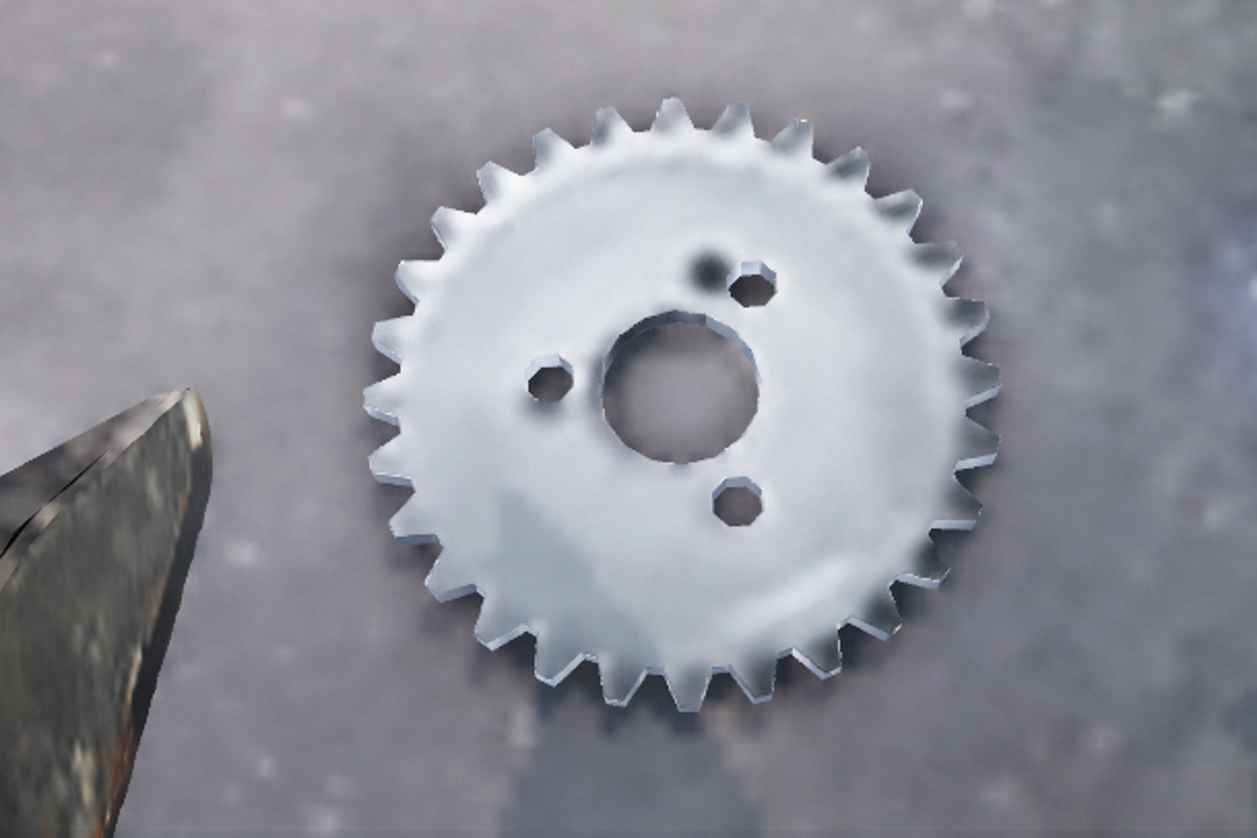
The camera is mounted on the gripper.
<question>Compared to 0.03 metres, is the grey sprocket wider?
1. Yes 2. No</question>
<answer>1</answer>
